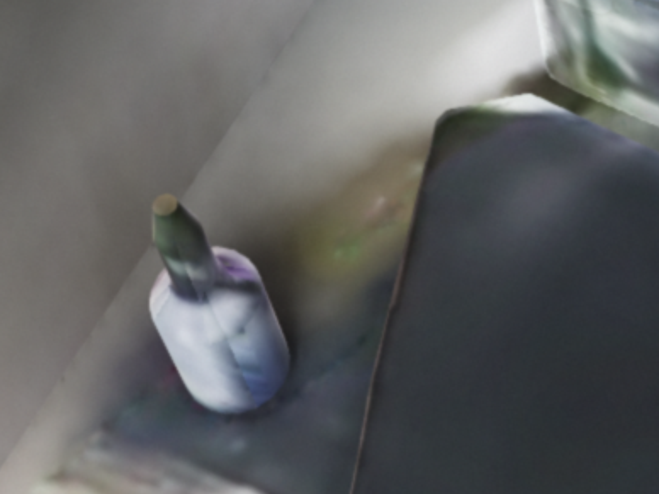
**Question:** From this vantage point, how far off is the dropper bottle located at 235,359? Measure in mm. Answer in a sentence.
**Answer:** By my estimate, the dropper bottle located at 235,359 is 337 mm from the camera.

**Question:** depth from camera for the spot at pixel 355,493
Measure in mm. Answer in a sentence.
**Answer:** Relative to the camera, the spot at pixel 355,493 sits at a depth of 317 mm.

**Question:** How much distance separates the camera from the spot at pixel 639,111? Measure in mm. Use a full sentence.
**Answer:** The distance between the camera and the spot at pixel 639,111 comes out to 367 mm.

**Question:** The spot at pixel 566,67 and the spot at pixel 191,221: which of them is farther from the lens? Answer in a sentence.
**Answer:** Of the spot at pixel 566,67 and the spot at pixel 191,221, the one farther from the camera is the spot at pixel 566,67.

